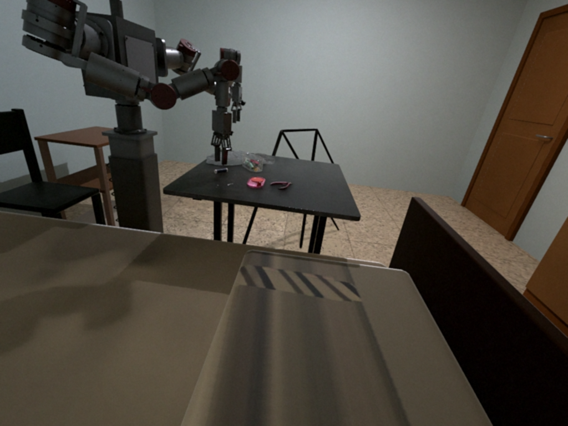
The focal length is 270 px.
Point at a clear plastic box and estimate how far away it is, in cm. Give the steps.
Location: (259, 159)
Edges: (242, 162), (273, 162)
Apparent size = 273 − 242 = 31 px
Real size ≈ 15.1 cm
Depth = focal length × real size ÷ apparent size = 270 × 15.1 ÷ 31 = 131.5 cm
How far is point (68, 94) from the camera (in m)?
2.247
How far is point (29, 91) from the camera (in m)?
1.929
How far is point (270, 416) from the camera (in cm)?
46.4
